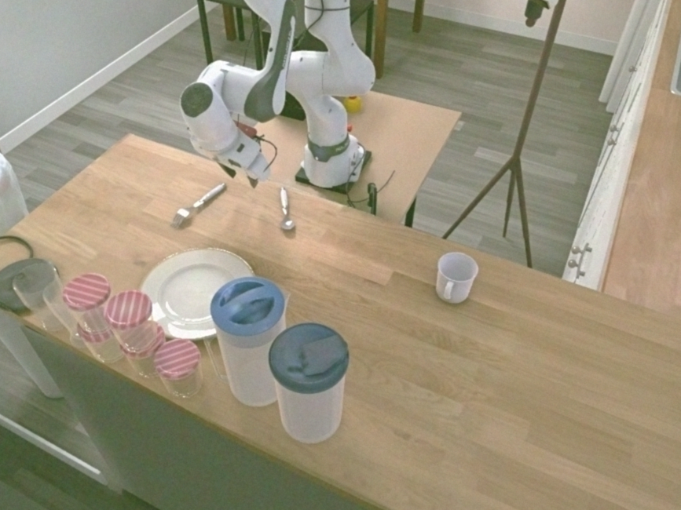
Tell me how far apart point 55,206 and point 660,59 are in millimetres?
1970

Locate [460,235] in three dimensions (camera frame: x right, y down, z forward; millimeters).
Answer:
(549, -88, 2729)

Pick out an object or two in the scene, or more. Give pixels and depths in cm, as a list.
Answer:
- white cup (455, 277): 133.2 cm
- translucent pitcher (250, 363): 100.2 cm

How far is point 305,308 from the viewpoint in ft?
4.21

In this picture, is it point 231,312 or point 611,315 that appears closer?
point 231,312

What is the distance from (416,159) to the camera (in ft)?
6.09

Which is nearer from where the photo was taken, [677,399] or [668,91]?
[677,399]

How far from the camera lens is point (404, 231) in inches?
56.99

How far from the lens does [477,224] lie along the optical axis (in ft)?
9.13

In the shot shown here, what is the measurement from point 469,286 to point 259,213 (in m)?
0.55

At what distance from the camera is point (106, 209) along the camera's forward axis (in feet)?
4.88

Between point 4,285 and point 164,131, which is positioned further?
point 164,131

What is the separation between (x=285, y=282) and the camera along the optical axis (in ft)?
4.37

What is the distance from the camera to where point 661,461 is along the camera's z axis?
106.4cm

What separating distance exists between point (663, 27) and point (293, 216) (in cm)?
172.5

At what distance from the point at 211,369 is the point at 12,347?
1.05 metres

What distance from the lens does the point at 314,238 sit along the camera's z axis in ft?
4.68

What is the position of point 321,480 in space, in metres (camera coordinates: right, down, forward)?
(-0.033, 0.391, 1.031)
